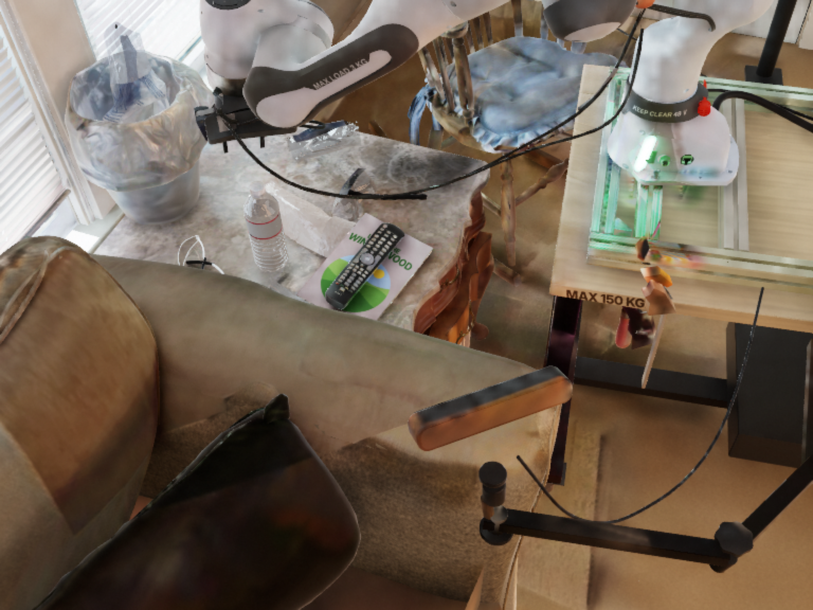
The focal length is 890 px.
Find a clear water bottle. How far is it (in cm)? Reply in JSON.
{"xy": [263, 234], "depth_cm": 159.4}
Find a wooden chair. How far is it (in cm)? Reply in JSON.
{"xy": [456, 32], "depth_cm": 192.2}
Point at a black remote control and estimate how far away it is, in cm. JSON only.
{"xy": [381, 243], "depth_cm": 165.7}
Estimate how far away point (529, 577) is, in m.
1.85
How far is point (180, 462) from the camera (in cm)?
144.1
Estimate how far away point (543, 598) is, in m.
1.82
